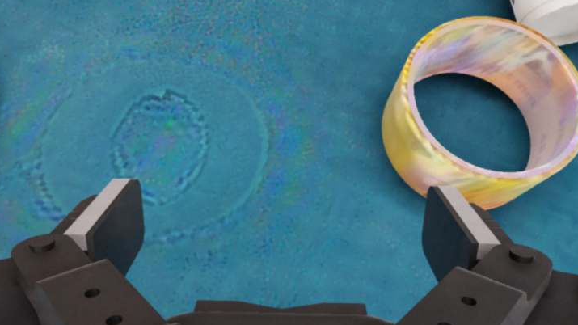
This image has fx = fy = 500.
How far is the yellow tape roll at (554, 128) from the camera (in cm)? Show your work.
Real span ≈ 10.0 cm
Opposite edges: (392, 164), (566, 56)
Apparent span = √((566 - 392)² + (164 - 56)²) = 205 px
Depth = focal length × real span / apparent span = 500 × 10.0 / 205 = 24.4 cm
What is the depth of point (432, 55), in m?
0.27
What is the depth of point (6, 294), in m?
0.10
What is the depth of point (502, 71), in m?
0.28
